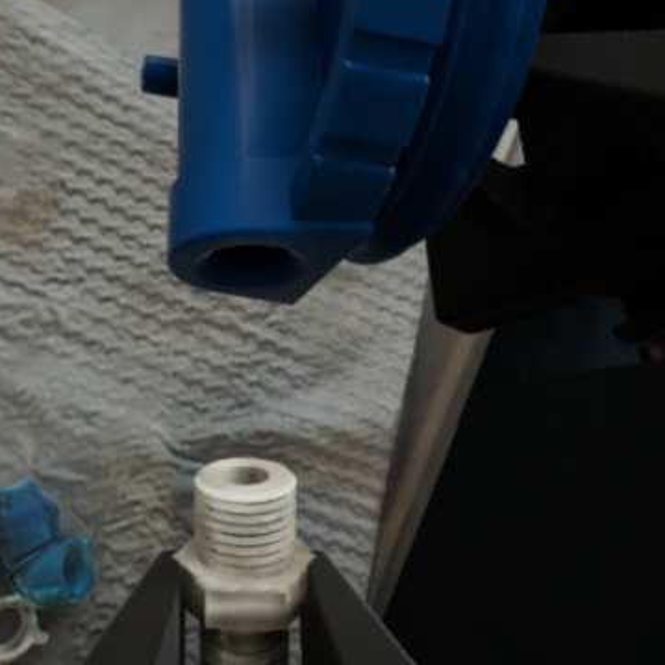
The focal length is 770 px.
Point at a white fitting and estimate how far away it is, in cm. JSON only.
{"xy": [245, 558], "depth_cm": 9.6}
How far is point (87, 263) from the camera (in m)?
0.278
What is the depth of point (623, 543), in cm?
161.2
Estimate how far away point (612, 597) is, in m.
1.568
